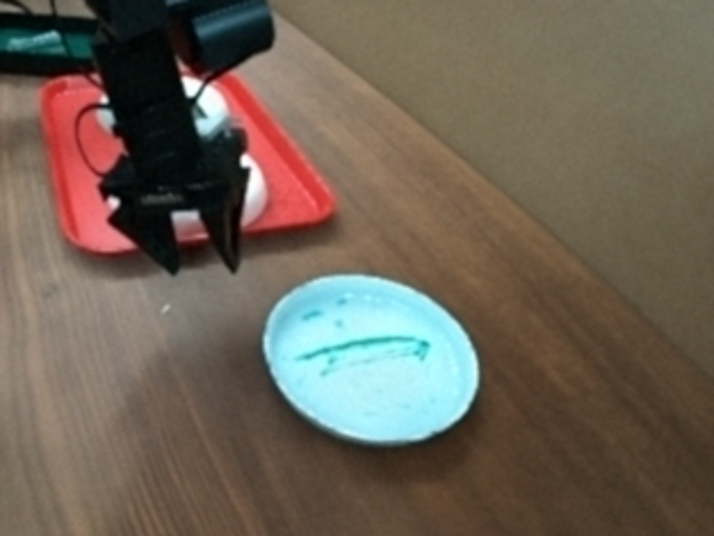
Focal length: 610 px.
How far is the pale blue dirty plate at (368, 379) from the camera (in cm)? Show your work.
Physical span ≈ 18.3 cm
Edges: (266, 360), (474, 360)
Span in the image = 474 - 266 = 208 px
Distance = focal length * physical span / span in the image = 610 * 18.3 / 208 = 53.7 cm
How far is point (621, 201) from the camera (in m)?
0.66
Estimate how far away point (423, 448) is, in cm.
45.8
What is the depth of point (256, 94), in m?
0.92
